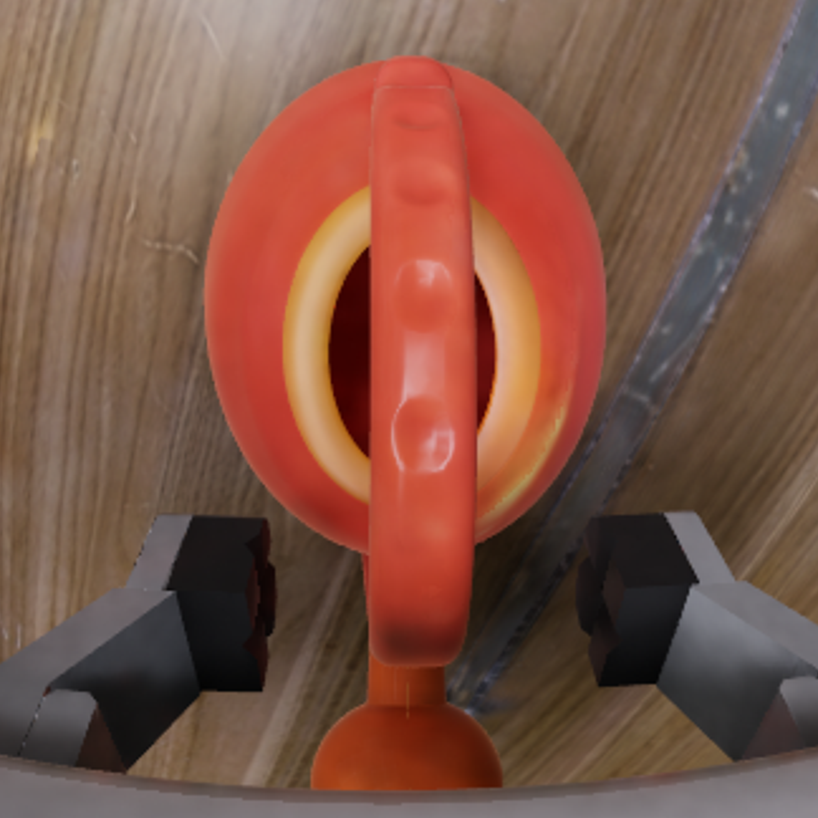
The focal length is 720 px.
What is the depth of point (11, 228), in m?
0.223
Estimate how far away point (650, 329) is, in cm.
24.1
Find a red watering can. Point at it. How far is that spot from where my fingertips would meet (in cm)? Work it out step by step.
Where the fingertips would meet: pixel (428, 550), depth ≈ 9.8 cm
Red watering can: pixel (443, 251), depth ≈ 9.8 cm
Forward = object depth − fingertip depth = 9.8 − 9.8 = 0.0 cm
Right of the fingertips ≈ 0.2 cm
Down from the fingertips ≈ -4.2 cm
Straight-line distance = √(forward² + right² + down²) = √(0.0² + 0.2² + (-4.2)²) = 4.2 cm
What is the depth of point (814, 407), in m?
0.255
